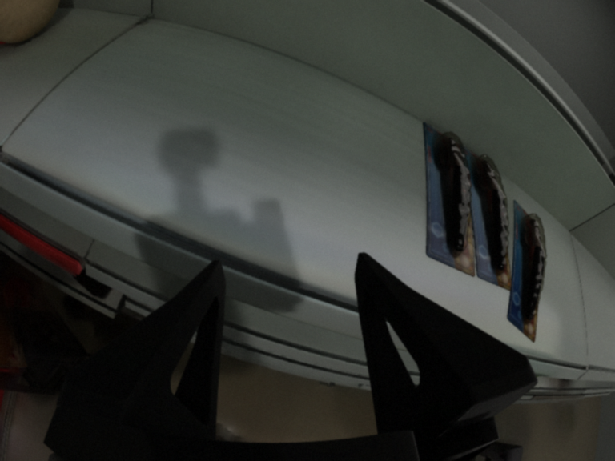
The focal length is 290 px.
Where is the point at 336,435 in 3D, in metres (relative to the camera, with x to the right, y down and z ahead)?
(0.163, 1.143, 1.320)

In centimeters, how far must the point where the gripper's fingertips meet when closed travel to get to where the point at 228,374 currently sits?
144.9

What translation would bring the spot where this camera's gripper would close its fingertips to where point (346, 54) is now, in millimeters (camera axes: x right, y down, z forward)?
(58, -245, 212)

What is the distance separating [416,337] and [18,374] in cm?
139.4

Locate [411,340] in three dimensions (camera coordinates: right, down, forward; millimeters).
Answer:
(25, 27, 64)

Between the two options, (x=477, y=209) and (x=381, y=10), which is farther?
(x=477, y=209)

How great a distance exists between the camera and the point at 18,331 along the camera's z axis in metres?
0.666

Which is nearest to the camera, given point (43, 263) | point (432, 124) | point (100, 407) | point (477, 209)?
point (100, 407)

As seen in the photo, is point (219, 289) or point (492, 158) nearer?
point (219, 289)

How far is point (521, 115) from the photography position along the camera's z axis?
12.26 inches

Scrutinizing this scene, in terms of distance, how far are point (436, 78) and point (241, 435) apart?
1.595 metres

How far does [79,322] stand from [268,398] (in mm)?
1085

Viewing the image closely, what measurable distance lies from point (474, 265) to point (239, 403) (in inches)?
54.85

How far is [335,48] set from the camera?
1.057 feet

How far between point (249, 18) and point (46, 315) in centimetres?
161.2

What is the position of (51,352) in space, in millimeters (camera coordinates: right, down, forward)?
(-1093, 522, 809)

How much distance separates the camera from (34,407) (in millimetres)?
816

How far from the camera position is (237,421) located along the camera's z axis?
1212 millimetres

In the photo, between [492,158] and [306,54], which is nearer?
[306,54]

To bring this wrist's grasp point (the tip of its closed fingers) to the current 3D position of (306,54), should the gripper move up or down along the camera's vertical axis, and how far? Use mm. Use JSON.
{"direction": "up", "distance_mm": 252}

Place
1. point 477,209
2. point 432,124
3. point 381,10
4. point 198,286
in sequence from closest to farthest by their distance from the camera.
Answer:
point 198,286
point 381,10
point 477,209
point 432,124

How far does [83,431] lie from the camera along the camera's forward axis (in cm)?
3.2

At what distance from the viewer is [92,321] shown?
1165 mm

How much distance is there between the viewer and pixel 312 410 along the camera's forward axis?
1.354 m

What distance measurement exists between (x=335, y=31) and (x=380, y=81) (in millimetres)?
92

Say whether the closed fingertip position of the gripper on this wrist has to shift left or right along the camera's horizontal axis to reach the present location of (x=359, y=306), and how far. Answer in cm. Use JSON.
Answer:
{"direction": "right", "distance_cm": 2.8}

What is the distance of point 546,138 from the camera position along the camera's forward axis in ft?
1.052
